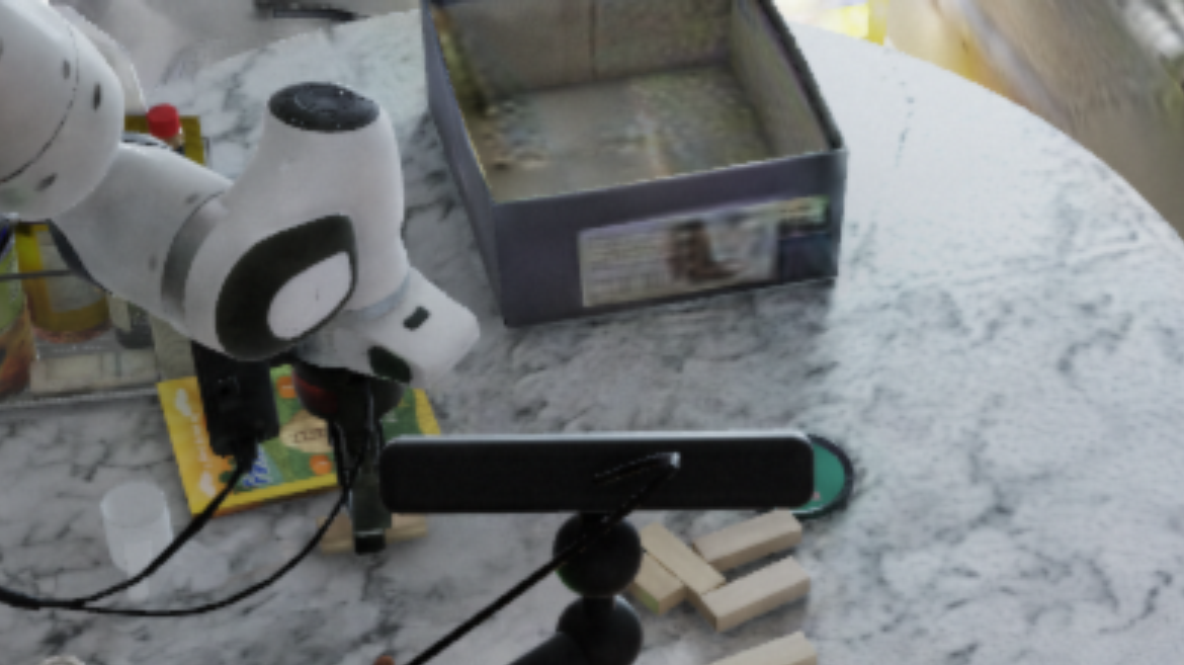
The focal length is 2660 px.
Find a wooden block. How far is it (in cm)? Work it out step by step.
Position in the image: (760, 545)
Edge pixels: (701, 557), (798, 522)
Size in pixels = sqrt((798 - 701)^2 + (557 - 522)^2) = 103 px
Real size: about 7.5 cm
Distance = focal length * real size / size in pixels = 2660 * 7.5 / 103 = 193.7 cm
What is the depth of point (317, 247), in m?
1.590
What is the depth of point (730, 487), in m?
1.053
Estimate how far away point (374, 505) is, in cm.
176.5
